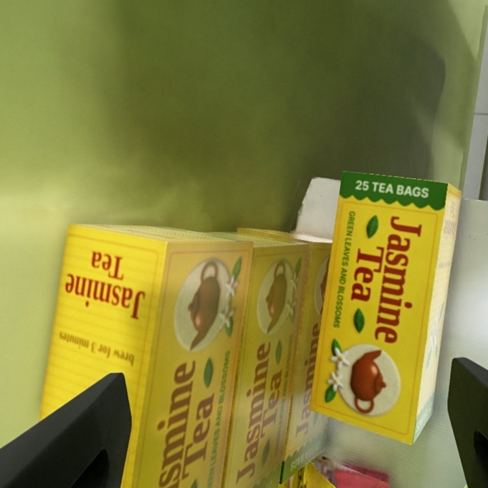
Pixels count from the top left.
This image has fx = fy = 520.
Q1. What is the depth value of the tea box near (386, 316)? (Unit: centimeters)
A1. roughly 28.1 centimeters

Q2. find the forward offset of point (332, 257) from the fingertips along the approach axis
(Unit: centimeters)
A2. roughly 17.5 centimeters

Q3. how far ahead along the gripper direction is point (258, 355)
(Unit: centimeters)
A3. roughly 12.4 centimeters

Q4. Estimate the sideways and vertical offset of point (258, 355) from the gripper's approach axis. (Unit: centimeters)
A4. 1.3 centimeters left; 8.8 centimeters down

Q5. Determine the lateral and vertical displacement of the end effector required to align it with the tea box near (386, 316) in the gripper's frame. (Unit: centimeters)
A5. 5.6 centimeters right; 8.4 centimeters down

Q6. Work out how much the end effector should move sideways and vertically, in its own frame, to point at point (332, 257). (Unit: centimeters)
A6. 2.8 centimeters right; 6.2 centimeters down

